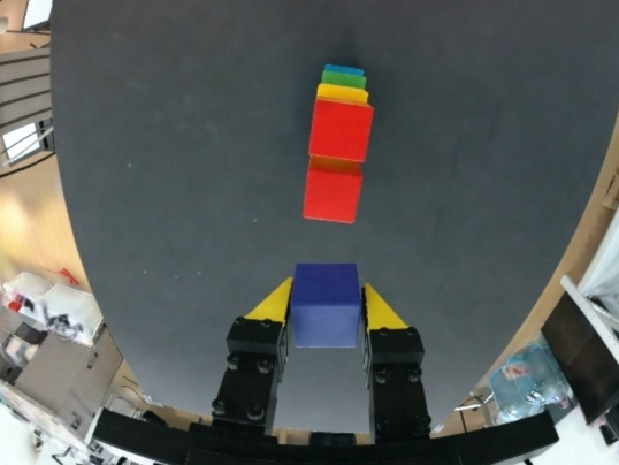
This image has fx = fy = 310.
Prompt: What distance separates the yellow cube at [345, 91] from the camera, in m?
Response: Its depth is about 0.167 meters.

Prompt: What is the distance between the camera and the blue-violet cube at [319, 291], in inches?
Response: Estimated at 5.2 inches.

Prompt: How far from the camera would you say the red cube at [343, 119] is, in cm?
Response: Roughly 14.8 centimeters.

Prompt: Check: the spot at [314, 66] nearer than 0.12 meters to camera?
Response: No

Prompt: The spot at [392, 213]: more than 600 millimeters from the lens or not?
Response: No

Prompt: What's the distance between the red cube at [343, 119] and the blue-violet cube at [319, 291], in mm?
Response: Roughly 86 millimeters in a straight line.

